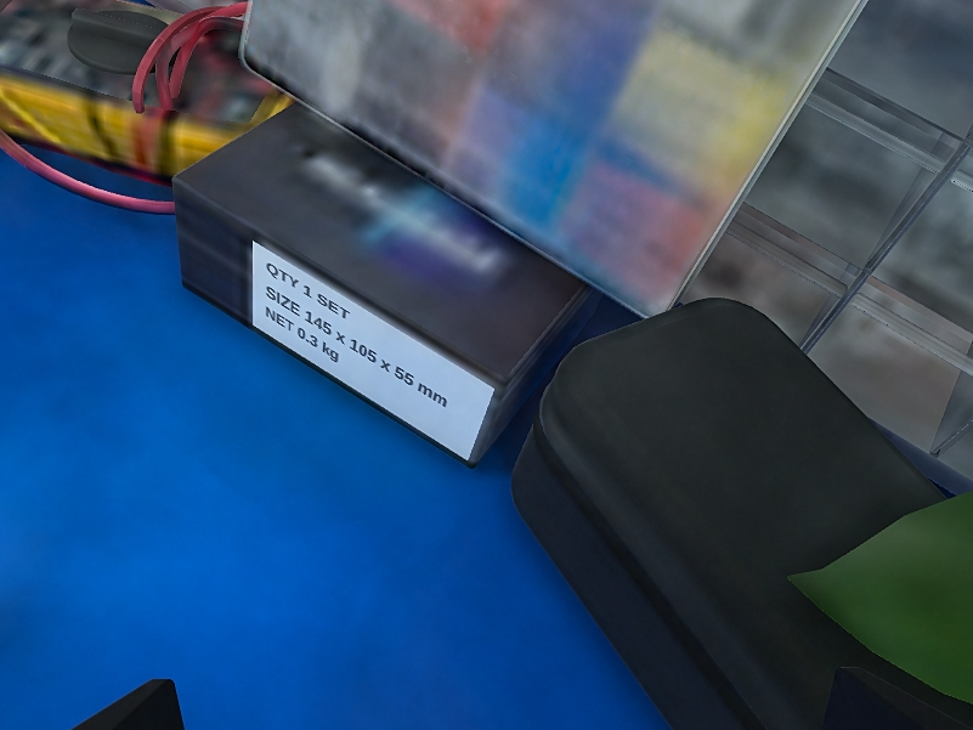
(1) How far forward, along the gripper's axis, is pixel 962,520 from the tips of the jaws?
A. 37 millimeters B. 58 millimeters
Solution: B
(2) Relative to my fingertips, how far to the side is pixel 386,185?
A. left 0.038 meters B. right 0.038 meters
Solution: A
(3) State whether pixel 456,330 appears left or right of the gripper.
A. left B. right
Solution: A
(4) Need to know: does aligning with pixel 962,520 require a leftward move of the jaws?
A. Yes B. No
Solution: B
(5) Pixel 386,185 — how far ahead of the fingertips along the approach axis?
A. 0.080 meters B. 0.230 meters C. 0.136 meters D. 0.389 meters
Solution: B
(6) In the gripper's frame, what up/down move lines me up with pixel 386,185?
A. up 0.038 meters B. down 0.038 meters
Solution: A
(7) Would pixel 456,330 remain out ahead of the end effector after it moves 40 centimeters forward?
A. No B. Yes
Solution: A
